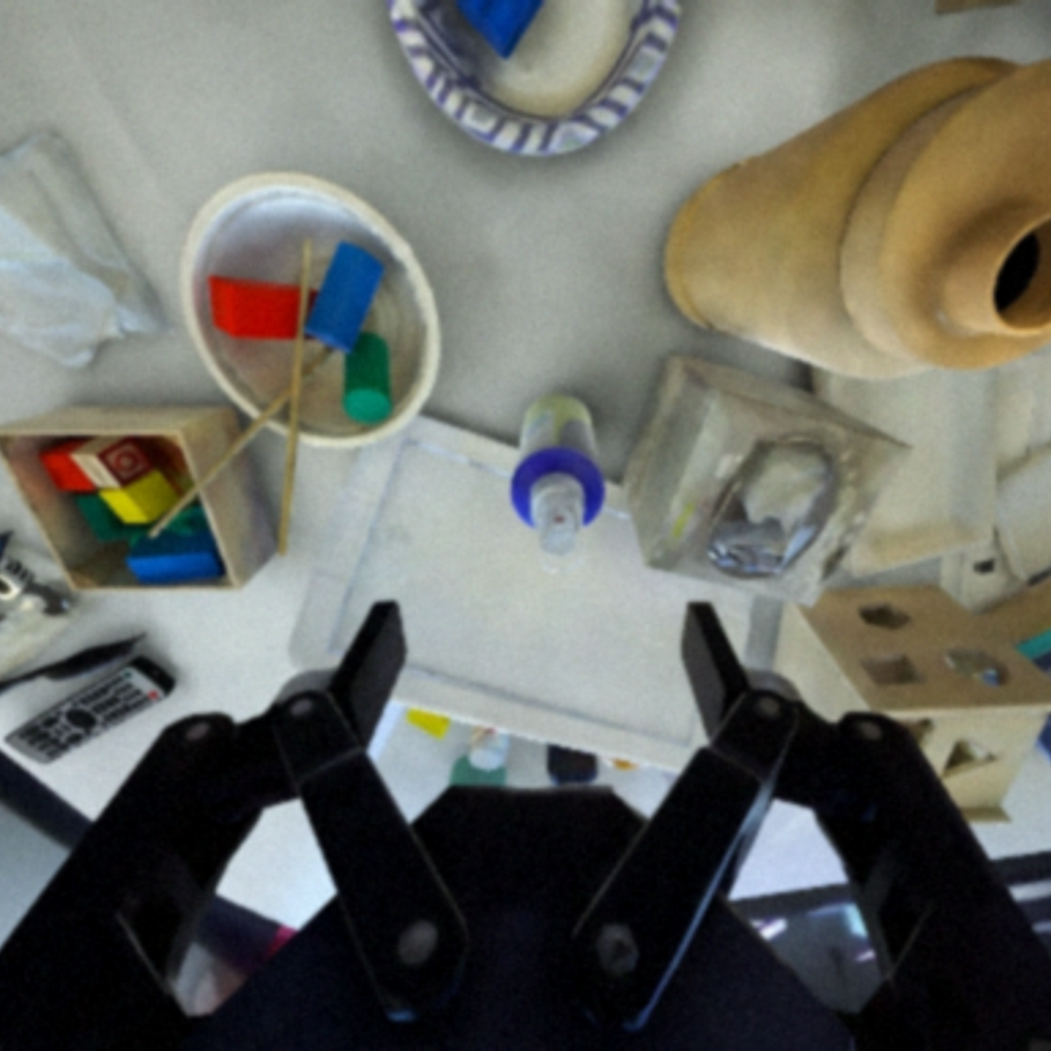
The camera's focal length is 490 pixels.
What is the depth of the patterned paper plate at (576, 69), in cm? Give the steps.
Real span: about 12.5 cm
Edge pixels: (419, 78), (654, 78)
Apparent span = 654 - 419 = 235 px
Depth = focal length * real span / apparent span = 490 * 12.5 / 235 = 26.1 cm
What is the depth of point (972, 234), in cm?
12.1
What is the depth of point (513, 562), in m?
0.377
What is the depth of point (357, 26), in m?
0.278
